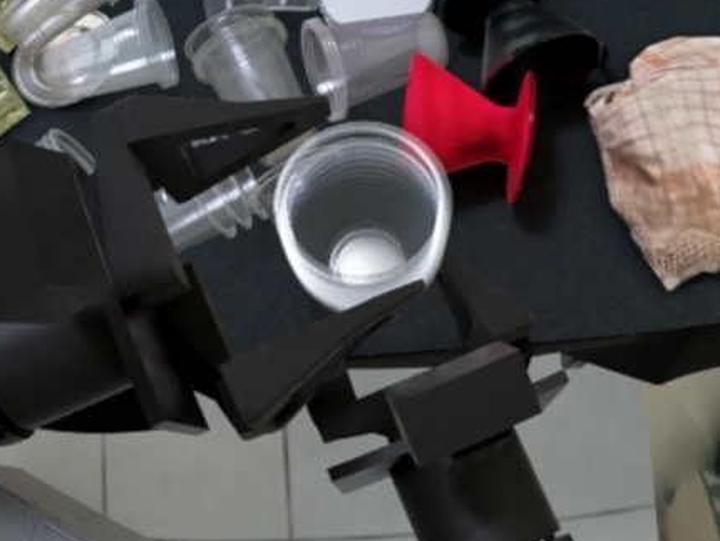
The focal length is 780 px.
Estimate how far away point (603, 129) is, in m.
0.487
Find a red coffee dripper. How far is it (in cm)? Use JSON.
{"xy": [469, 141], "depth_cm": 46.3}
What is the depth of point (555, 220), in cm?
50.2
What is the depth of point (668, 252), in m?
0.469
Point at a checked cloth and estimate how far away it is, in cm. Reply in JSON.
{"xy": [662, 195], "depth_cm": 45.3}
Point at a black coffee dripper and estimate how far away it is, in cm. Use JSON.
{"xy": [545, 47], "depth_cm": 52.8}
